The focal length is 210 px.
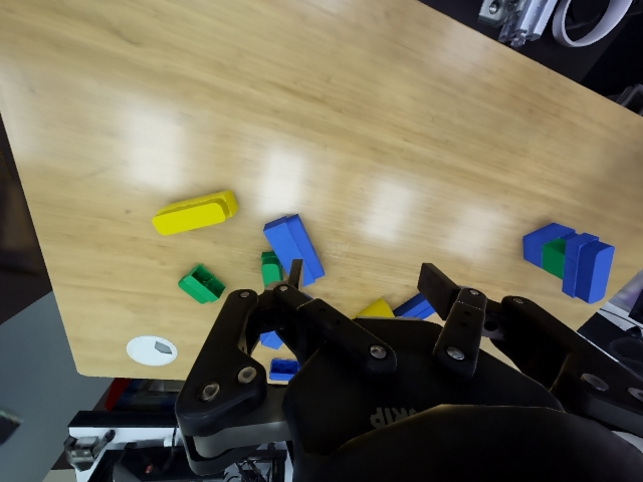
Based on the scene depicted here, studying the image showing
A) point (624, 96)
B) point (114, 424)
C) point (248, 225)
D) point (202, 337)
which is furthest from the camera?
point (624, 96)

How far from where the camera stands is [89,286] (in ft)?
1.215

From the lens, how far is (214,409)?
56 millimetres

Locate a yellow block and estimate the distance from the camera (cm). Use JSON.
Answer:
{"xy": [201, 215], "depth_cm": 28.1}

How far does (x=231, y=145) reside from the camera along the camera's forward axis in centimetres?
30.1

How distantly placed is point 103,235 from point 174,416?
48.3 cm

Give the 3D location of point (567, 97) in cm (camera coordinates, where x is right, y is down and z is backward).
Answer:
(37.4, -21.8, -32.6)

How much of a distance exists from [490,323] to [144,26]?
42.0cm

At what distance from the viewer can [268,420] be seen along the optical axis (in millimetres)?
61

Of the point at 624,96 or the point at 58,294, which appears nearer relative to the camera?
the point at 58,294

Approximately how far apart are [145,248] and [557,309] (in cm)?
94.0

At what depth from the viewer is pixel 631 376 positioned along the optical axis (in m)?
0.068

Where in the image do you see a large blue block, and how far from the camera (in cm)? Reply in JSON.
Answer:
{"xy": [286, 244], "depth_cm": 34.5}

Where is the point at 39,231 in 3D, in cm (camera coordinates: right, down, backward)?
(-42.2, -1.4, -32.1)

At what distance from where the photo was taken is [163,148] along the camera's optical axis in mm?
292

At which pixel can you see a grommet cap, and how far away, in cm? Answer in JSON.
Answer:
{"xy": [142, 348], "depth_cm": 44.4}

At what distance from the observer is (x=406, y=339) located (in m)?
0.082

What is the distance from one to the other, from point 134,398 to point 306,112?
2.628 ft

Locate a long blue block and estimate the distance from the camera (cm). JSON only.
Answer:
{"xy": [586, 256], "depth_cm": 33.6}

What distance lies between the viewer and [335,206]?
1.178ft

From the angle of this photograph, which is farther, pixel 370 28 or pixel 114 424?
pixel 114 424
